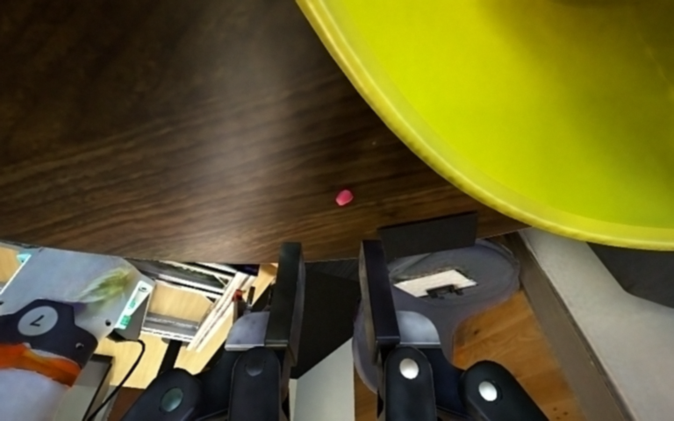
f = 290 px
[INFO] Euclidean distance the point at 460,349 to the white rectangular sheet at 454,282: 69.8 cm
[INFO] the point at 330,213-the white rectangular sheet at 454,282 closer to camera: the point at 330,213
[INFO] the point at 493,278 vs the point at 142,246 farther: the point at 493,278
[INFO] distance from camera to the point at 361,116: 10.9 cm
